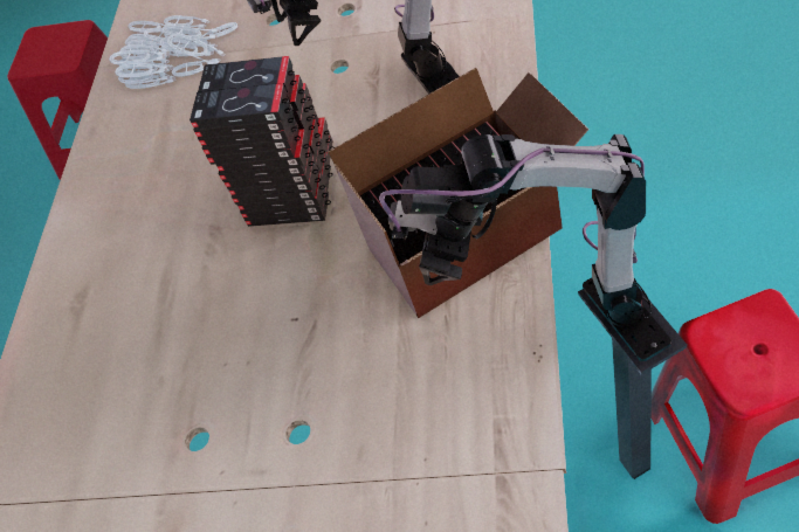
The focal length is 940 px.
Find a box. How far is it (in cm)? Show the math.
Location: (233, 103)
Edge pixels: (192, 111), (288, 101)
Span in pixels = √((288 − 192)² + (111 − 101)²) = 97 px
Physical span ≈ 19.4 cm
Distance from the camera = focal length × physical span ÷ span in pixels = 940 × 19.4 ÷ 97 = 188.0 cm
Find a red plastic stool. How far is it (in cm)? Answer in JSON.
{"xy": [736, 360], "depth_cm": 202.6}
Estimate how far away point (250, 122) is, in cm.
184.2
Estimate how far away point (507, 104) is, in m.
1.93
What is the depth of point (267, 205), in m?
2.06
